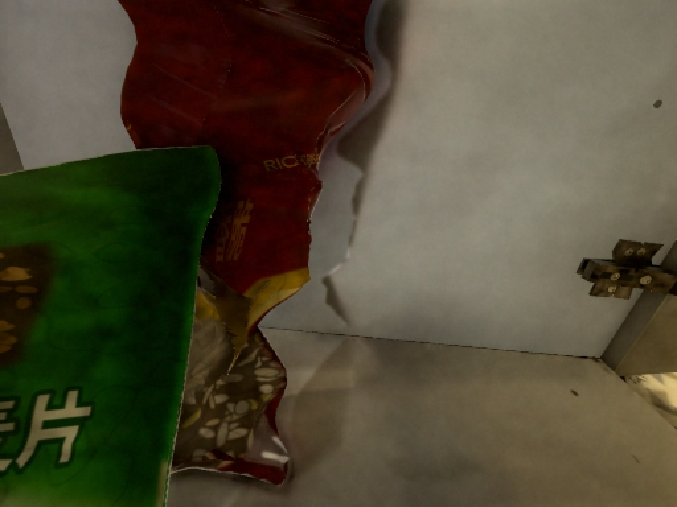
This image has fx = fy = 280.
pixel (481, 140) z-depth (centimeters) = 22.0
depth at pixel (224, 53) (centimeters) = 15.6
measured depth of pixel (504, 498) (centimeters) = 18.0
